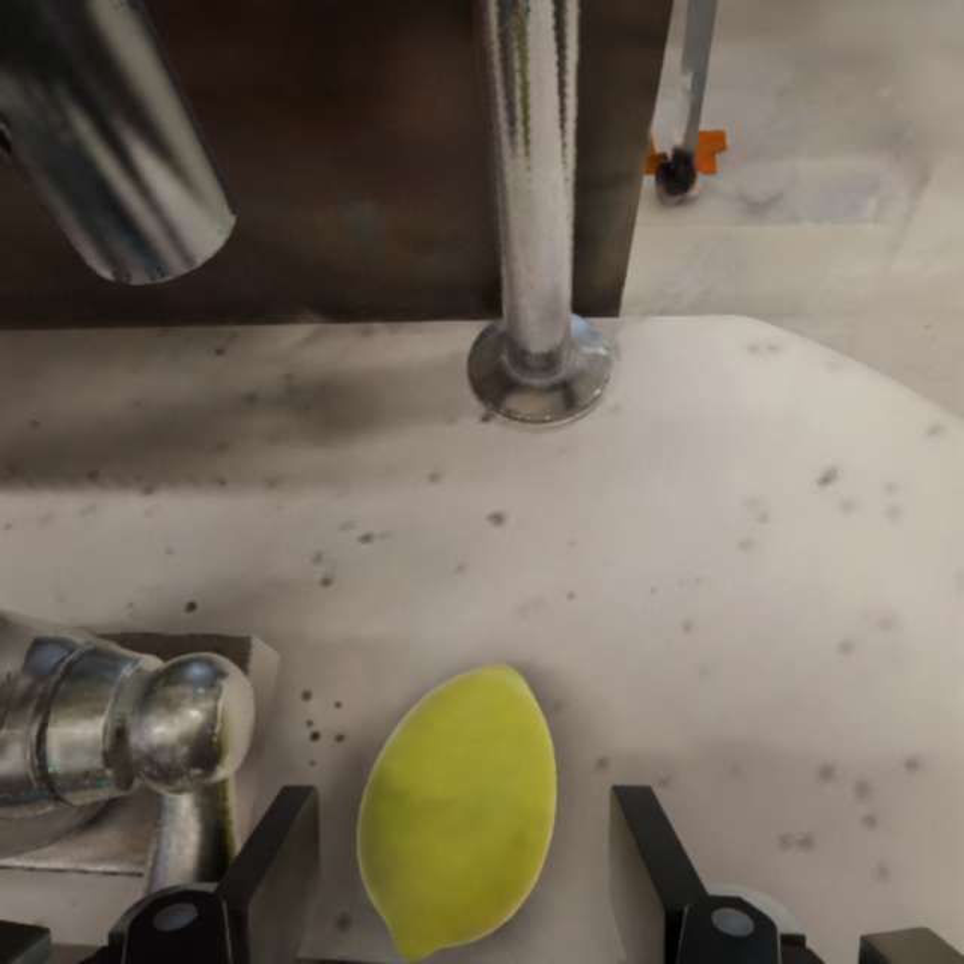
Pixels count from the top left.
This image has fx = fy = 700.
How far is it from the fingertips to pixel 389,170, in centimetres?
Distance is 15.6 cm.
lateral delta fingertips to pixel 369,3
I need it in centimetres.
From here, 2.0 cm to the left.
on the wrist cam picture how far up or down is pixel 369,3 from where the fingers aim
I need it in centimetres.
16.5 cm up in the tool frame.
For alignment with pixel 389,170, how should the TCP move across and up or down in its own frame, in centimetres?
It's 2.1 cm to the left and 14.5 cm up in the gripper's frame.
